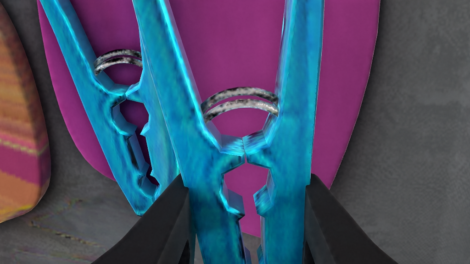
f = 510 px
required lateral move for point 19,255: left
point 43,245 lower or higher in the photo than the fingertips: lower
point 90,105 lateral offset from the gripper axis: left: 4.8 cm
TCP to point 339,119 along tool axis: 4.8 cm
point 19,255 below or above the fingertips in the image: below
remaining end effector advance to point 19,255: 4.4 cm
